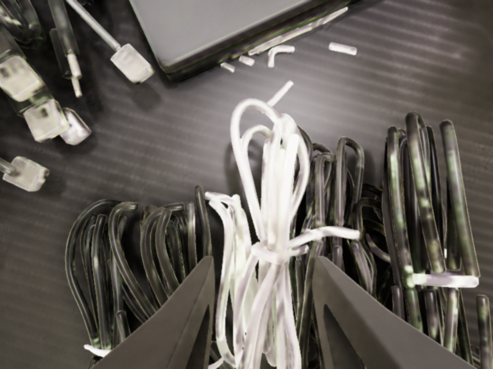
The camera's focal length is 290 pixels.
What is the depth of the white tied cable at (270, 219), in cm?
10.2
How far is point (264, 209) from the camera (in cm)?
10.0
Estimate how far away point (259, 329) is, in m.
0.093
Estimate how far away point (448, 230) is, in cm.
9.6
